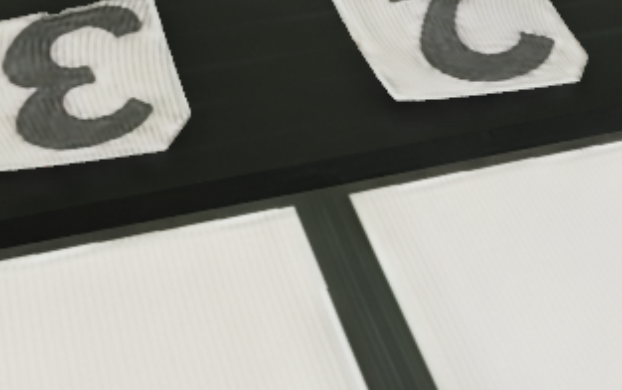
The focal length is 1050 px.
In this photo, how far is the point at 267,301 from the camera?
0.231 m

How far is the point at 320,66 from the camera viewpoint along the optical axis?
11.29 inches

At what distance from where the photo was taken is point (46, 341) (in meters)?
0.221

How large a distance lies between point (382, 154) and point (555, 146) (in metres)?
0.044

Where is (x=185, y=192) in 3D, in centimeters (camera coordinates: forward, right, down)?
(25.3, -3.0, -0.1)

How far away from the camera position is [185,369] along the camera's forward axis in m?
0.217

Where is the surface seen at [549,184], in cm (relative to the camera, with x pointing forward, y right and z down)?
(25.8, 5.8, -0.2)

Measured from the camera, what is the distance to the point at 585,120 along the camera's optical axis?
276mm

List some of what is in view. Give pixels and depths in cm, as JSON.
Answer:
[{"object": "label", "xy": [410, 14], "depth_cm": 30.2}]

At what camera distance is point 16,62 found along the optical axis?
28.1 cm

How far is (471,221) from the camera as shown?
0.817ft

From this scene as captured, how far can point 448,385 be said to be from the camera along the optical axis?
217 millimetres
